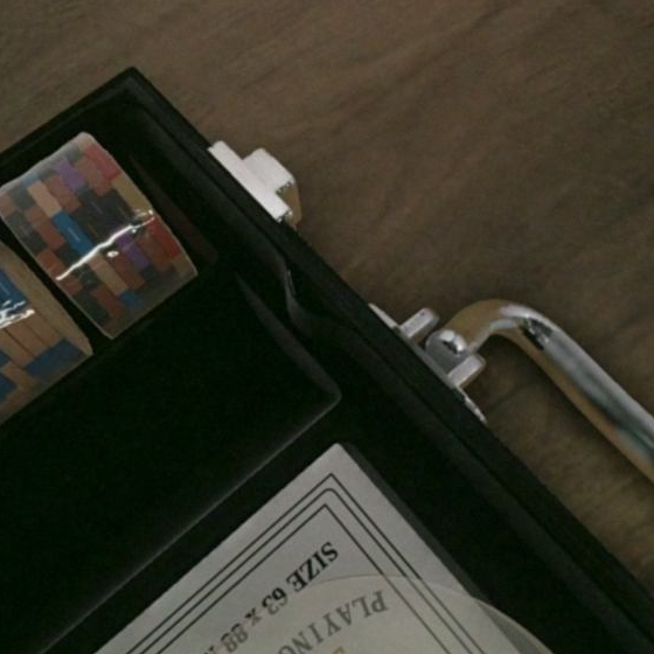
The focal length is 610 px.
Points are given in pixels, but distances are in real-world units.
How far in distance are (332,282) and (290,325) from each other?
0.53 inches

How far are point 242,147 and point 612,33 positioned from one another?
118 mm

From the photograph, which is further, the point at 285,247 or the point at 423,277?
the point at 423,277

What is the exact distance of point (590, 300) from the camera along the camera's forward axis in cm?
15.7

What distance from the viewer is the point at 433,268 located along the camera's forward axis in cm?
16.2

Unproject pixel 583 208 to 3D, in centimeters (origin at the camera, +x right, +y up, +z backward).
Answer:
(7.0, 3.2, -16.6)

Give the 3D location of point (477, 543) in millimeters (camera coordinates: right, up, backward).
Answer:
(28, -41, -115)

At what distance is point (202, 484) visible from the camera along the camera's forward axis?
13.6 centimetres

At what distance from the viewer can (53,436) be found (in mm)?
136

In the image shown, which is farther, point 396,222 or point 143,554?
point 396,222

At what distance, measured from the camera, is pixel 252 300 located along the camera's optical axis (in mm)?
142

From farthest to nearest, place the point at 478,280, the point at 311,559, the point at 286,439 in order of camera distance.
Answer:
1. the point at 478,280
2. the point at 286,439
3. the point at 311,559

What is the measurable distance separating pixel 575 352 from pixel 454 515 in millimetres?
52

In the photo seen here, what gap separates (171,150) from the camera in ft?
0.473

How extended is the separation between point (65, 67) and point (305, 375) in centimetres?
13.2

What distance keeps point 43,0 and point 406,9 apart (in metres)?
0.121

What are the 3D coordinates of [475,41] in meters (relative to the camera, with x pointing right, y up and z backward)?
(0.046, 0.088, -0.189)

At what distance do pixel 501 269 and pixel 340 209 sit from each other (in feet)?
0.153

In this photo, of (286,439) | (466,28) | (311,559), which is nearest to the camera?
(311,559)

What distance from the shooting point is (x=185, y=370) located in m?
0.145

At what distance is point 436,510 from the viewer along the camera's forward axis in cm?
11.7

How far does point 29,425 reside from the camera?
13.1cm
